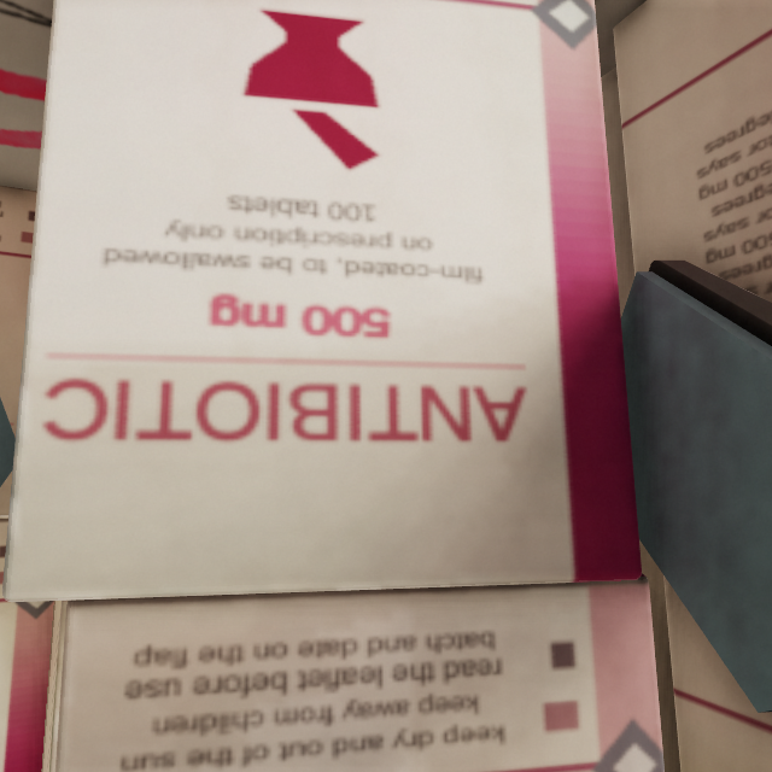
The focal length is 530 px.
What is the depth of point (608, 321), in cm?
6.5
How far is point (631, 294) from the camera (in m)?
0.067
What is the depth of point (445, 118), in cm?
6.6
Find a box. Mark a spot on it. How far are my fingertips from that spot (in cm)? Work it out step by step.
Where the fingertips would meet: pixel (304, 369), depth ≈ 7.1 cm
Box: pixel (259, 247), depth ≈ 6.0 cm
Ahead = object depth - fingertip depth = 6.0 - 7.1 = -1.1 cm
Right of the fingertips ≈ -0.4 cm
Down from the fingertips ≈ -1.3 cm
Distance = √(ahead² + right² + down²) = √((-1.1)² + (-0.4)² + (-1.3)²) = 1.7 cm
